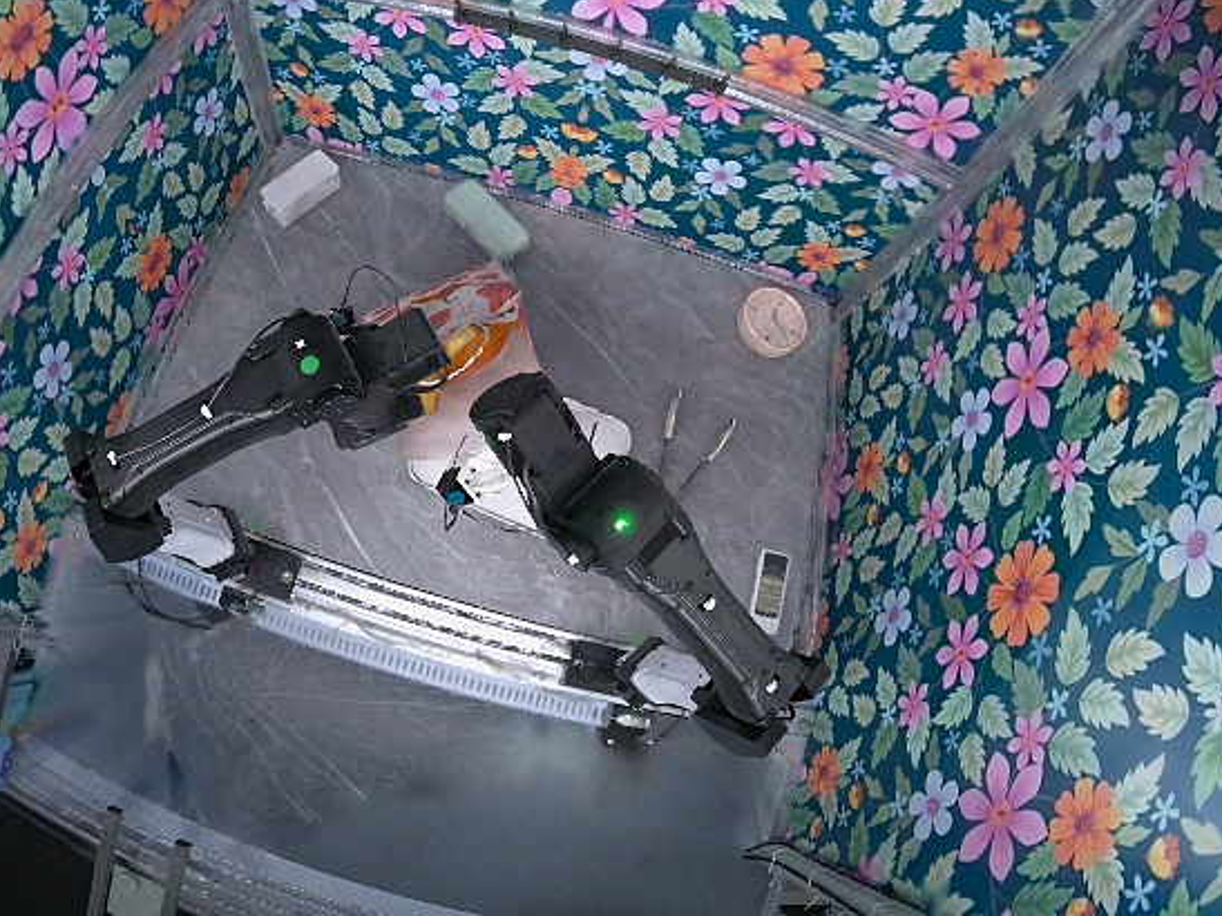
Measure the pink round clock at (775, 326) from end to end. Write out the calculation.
Real size ≈ 12.4 cm
Endpoints: (746, 297), (795, 346)
Apparent size = √((795 - 746)² + (346 - 297)²) = 69 px
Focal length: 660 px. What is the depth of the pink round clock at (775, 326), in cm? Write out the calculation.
Depth = focal length × real size / apparent size = 660 × 12.4 / 69 = 118.6 cm
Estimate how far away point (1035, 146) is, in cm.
70.1
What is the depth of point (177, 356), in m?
0.998
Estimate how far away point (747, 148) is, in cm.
97.9
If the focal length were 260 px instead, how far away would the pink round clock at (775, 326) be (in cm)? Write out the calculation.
Depth = focal length × real size / apparent size = 260 × 12.4 / 69 = 46.7 cm
